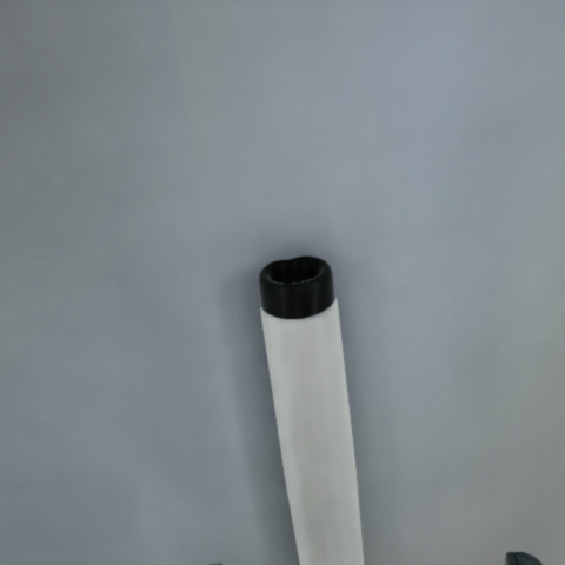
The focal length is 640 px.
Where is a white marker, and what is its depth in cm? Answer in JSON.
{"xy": [316, 433], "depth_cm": 9.2}
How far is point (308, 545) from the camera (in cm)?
10.3
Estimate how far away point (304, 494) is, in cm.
9.7
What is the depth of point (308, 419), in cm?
9.0
